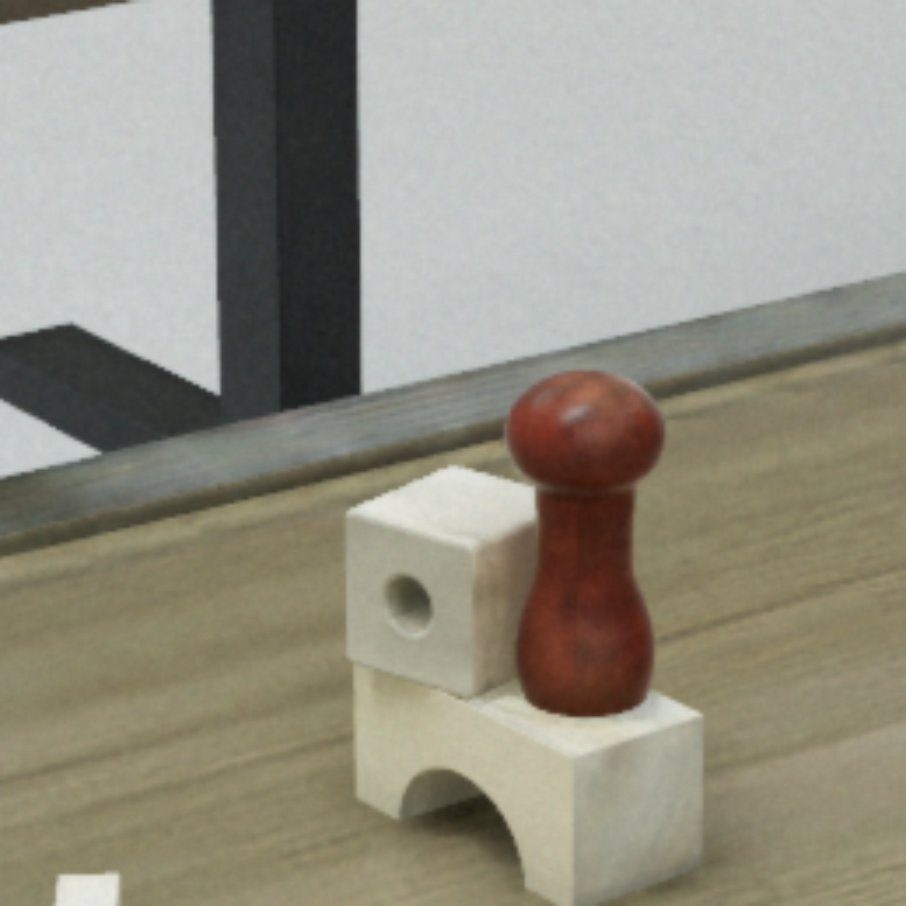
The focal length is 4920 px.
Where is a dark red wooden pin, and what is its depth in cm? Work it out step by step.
Position in the image: (571, 432)
Edge pixels: (584, 371), (584, 716)
Span in the image = 716 - 371 = 345 px
Physical span ~ 6.0 cm
Distance from the camera = focal length * physical span / span in the image = 4920 * 6.0 / 345 = 85.6 cm
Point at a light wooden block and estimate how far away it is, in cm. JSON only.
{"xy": [624, 774], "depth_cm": 84.0}
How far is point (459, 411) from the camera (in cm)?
108.7
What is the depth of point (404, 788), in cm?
87.4
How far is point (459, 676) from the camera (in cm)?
85.4
